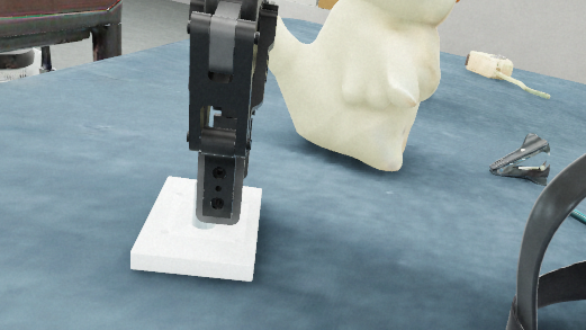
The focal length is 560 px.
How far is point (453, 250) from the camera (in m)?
0.365
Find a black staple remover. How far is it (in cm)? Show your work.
Position in the image: (541, 172)
Edge pixels: (517, 177), (527, 134)
Size in pixels = sqrt((527 - 517)^2 + (177 - 134)^2) = 44 px
True size: about 4.3 cm
Depth = focal length * true size / size in pixels = 560 * 4.3 / 44 = 54.7 cm
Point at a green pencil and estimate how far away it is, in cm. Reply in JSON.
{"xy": [577, 214], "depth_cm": 45.6}
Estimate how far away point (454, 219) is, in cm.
41.3
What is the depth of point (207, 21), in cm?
21.1
